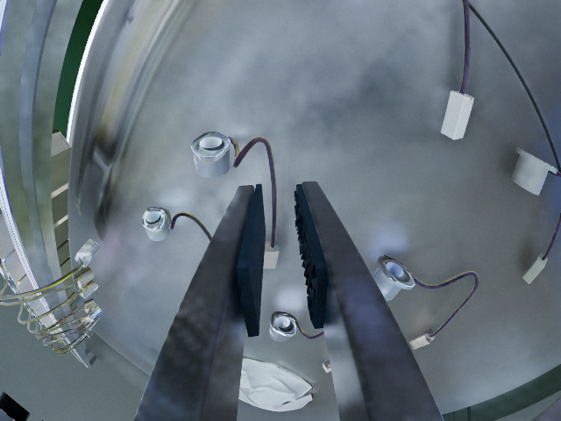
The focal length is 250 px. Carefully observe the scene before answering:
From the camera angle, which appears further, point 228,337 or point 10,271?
point 10,271

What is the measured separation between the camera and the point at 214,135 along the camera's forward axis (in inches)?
5.94

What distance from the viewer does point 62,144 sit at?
0.135 meters

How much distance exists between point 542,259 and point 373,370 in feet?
0.705

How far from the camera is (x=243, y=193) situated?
0.084 metres

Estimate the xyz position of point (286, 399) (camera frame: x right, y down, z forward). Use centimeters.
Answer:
(1.0, 32.0, 34.0)

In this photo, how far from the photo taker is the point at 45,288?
0.123m

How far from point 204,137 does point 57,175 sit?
0.132 meters

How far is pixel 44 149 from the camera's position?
79 mm

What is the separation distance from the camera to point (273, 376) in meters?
0.326

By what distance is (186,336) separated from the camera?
0.030 metres

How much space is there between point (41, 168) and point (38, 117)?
0.034 meters

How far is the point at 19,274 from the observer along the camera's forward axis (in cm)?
12.6

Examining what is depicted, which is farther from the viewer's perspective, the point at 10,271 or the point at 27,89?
the point at 10,271

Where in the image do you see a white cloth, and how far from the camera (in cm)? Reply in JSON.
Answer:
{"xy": [259, 385], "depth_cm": 33.3}

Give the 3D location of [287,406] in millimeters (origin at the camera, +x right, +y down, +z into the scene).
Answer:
(13, 348, 350)

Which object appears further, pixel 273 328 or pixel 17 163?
pixel 273 328

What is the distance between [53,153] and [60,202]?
6.5 centimetres
